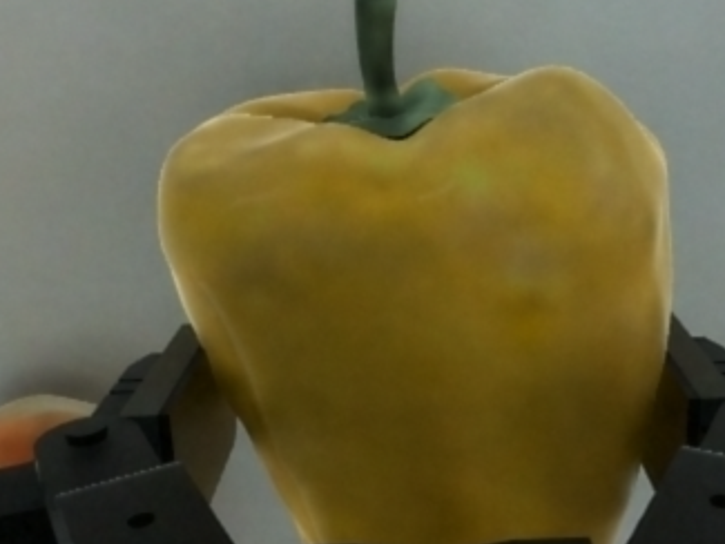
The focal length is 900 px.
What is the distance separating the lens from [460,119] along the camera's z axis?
111mm

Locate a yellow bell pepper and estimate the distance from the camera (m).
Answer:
[375, 373], 0.117 m

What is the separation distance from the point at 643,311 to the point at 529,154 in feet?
0.082

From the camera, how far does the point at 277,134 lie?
0.121 m

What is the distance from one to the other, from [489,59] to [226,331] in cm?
12.2

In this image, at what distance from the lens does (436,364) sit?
0.379 ft

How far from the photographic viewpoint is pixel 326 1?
0.697 ft

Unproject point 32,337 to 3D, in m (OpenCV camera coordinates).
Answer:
(-0.086, 0.017, 0.245)

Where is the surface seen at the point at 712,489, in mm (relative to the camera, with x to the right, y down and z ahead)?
(33, 20, 82)

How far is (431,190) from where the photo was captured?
0.108 m

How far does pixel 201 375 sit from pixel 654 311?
0.216 feet

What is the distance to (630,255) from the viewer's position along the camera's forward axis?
0.357 feet

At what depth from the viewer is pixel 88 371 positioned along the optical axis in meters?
0.247

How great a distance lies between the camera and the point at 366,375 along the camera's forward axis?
117 millimetres
